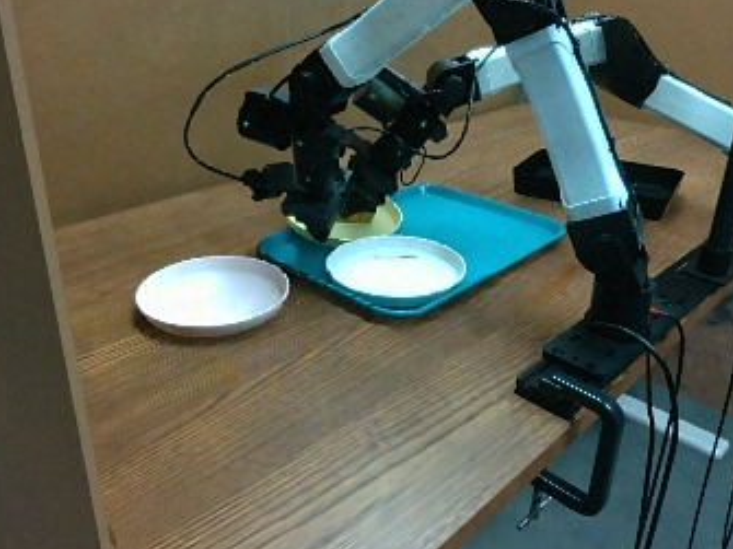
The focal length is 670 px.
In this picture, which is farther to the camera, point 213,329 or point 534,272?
point 534,272

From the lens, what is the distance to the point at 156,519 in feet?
1.762

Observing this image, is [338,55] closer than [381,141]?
Yes

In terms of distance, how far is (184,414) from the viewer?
25.64 inches

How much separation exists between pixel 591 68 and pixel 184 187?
28.27 inches

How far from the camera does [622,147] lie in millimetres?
1508

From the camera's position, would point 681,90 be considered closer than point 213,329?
No

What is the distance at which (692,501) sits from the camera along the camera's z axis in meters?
1.560

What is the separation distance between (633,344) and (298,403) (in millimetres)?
356

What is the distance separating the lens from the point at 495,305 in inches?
33.55

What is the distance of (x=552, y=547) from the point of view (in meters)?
1.439

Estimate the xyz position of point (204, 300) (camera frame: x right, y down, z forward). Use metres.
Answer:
(-0.202, 0.032, 0.842)

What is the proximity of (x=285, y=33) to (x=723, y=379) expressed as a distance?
1432 mm

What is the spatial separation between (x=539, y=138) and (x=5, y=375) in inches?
53.93

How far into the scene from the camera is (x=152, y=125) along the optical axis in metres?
1.131

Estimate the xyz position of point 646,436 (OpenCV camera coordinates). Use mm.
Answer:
(711, 409, 1756)

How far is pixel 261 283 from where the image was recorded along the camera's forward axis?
2.907 ft
